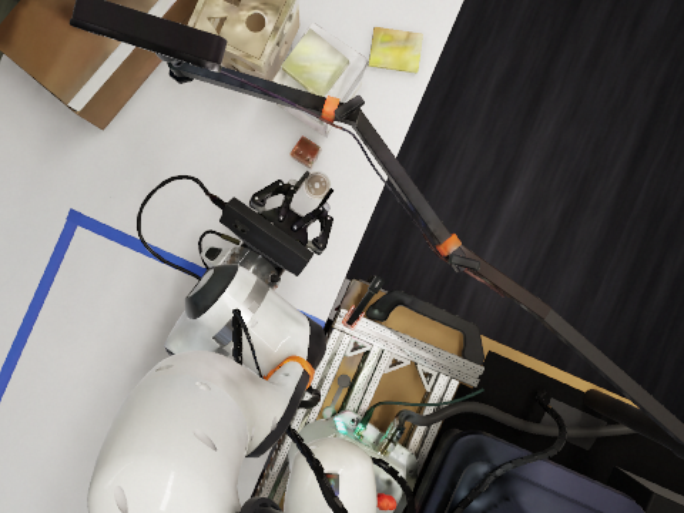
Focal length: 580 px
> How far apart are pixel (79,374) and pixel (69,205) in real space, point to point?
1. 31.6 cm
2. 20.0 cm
1
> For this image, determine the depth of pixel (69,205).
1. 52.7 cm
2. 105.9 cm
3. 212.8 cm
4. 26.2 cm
2
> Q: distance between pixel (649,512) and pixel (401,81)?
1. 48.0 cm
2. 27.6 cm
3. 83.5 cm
3
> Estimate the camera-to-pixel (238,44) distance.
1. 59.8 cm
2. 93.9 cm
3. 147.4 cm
2
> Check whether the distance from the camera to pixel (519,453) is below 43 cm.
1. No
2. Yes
1
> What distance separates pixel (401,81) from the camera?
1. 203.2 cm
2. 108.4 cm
2
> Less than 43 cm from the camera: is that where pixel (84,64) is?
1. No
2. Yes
1
